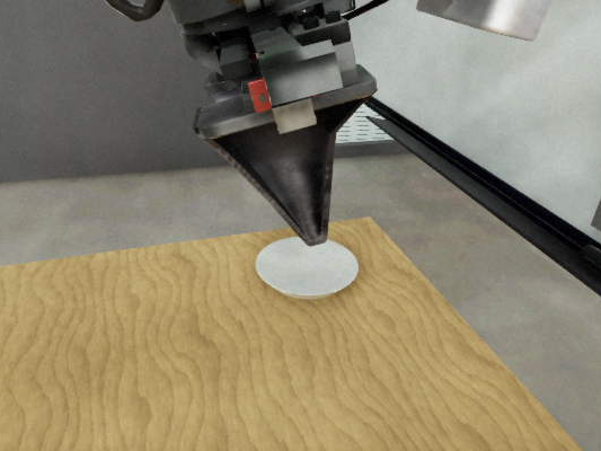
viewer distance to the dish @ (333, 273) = 23.5 cm
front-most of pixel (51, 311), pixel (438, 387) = pixel (438, 387)
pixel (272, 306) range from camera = 22.0 cm
